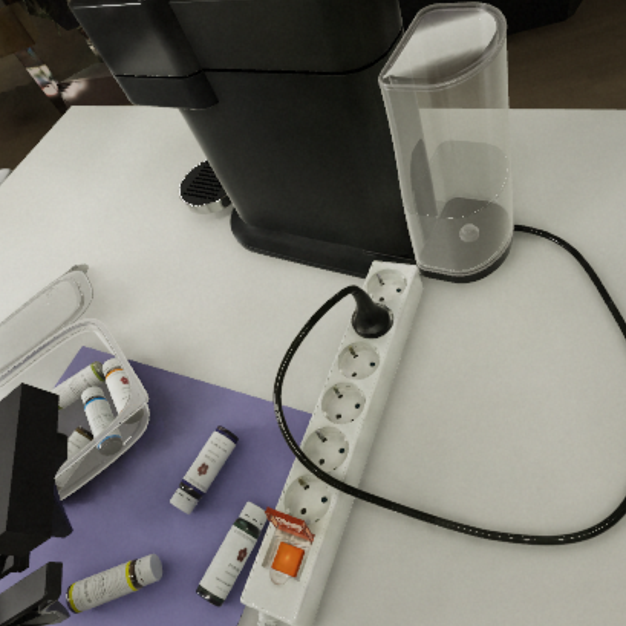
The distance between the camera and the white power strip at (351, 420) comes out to 19.5 inches.
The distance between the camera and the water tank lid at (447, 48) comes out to 15.8 inches.
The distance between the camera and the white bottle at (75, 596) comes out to 18.9 inches.
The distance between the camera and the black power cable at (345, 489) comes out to 17.1 inches.
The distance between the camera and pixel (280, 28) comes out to 16.3 inches.
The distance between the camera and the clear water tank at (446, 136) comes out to 16.5 inches.
